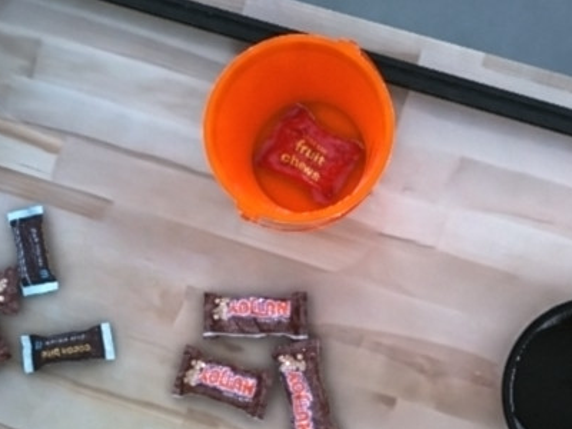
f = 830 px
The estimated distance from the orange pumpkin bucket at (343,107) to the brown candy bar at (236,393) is 27.5 cm.
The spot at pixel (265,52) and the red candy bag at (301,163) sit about 12.0 cm from each other.
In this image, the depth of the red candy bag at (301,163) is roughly 75.3 cm.
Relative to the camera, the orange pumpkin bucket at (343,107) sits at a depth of 76.3 cm.
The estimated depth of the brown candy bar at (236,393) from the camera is 73.2 cm.
